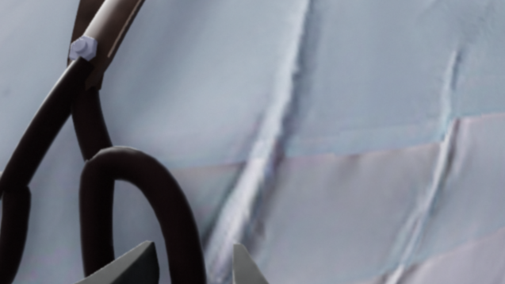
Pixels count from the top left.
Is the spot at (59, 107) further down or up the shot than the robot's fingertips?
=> up
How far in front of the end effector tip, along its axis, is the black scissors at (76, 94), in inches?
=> 1.2
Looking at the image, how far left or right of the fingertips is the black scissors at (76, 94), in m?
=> 0.048 to the left
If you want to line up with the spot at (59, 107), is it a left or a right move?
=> left
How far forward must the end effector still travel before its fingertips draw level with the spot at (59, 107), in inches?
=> 1.0
